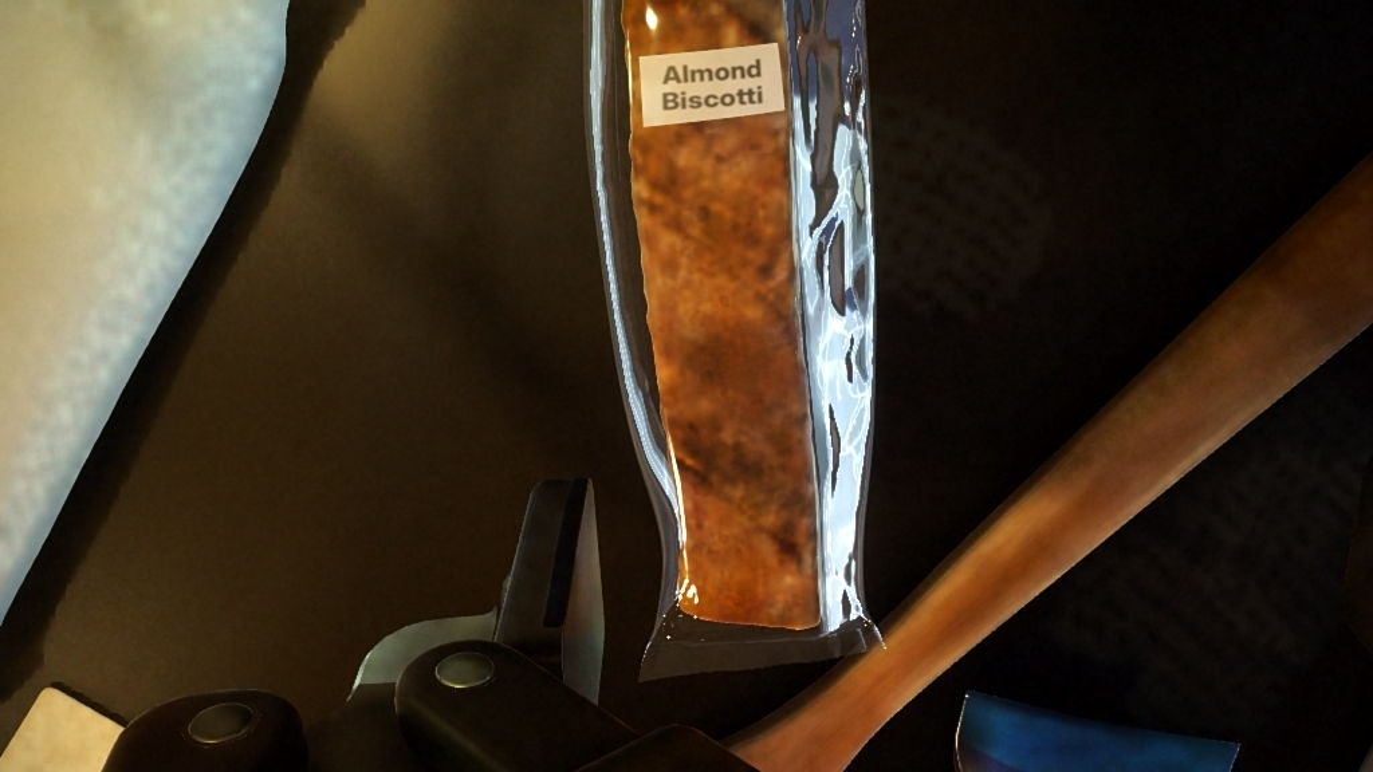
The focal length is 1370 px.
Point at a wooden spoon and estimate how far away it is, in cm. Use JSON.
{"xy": [1189, 420], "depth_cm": 23.3}
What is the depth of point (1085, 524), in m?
0.239
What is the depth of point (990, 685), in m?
0.261
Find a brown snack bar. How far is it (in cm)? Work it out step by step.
Pixel: (734, 373)
Edges: (611, 341), (876, 328)
Size in the image = √((876 − 611)² + (341 − 328)²) = 265 px
Physical size ≈ 4.4 cm
Distance from the camera = focal length × physical size ÷ size in the image = 1370 × 4.4 ÷ 265 = 22.7 cm
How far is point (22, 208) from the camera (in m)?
0.196
